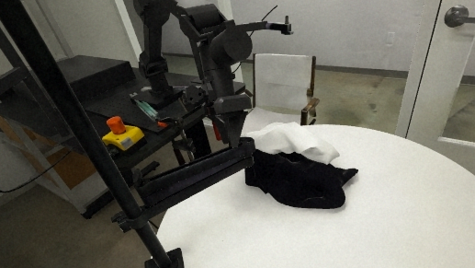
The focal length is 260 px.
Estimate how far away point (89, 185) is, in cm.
182.4
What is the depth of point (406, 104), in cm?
148.6
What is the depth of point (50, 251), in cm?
150.7
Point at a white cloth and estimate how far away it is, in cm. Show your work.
Location: (298, 134)
Endpoints: (289, 153), (295, 122)
Span in pixels = √((295 - 289)² + (153 - 122)²) = 32 px
Real span ≈ 9.9 cm
Distance = focal length · real span / span in pixels = 260 · 9.9 / 32 = 80.4 cm
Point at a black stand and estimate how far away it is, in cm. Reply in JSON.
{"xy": [48, 65], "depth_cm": 31.8}
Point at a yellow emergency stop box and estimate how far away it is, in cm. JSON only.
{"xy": [130, 136], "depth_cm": 73.1}
